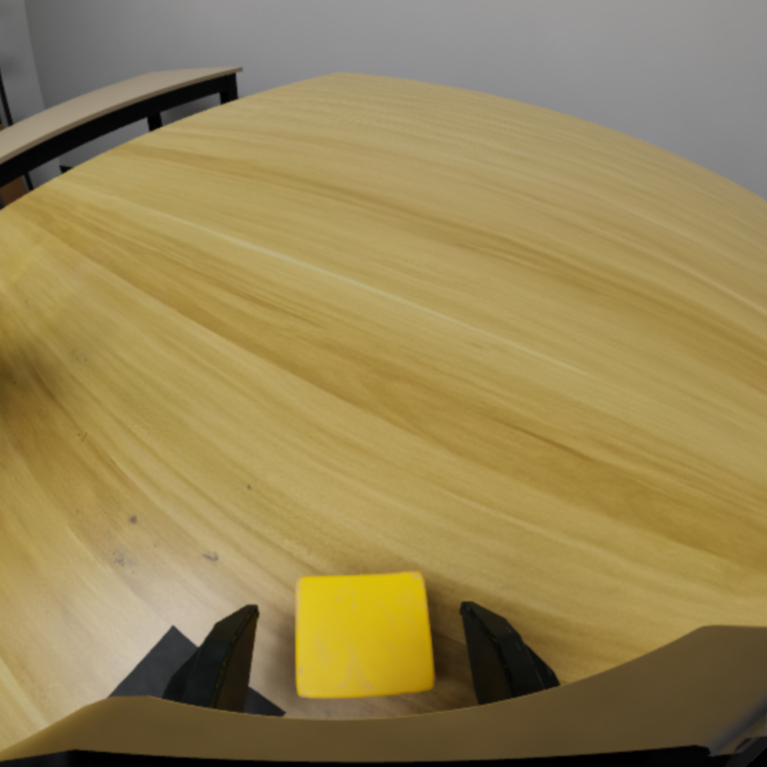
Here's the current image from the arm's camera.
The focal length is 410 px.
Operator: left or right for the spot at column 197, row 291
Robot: left
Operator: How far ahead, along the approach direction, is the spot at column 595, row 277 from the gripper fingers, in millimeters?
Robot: 196 millimeters
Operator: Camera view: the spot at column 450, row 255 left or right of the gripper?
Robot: right
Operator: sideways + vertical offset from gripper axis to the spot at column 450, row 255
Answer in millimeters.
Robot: 76 millimeters right and 123 millimeters up
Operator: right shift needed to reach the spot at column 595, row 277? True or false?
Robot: true
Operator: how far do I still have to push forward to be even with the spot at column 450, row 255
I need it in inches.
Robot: 8.4 inches
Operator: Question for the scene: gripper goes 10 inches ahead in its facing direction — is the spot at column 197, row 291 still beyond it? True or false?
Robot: false
